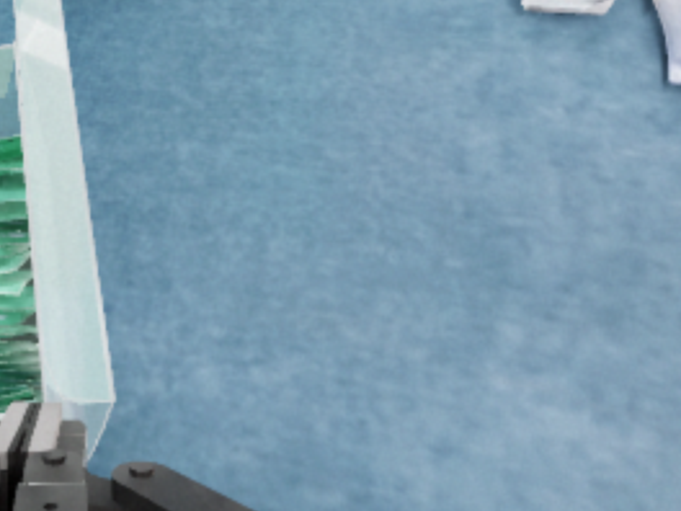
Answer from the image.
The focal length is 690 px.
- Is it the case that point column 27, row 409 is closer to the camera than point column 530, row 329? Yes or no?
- Yes.
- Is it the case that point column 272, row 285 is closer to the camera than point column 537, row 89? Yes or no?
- Yes.
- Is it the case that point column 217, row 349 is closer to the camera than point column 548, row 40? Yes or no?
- Yes.
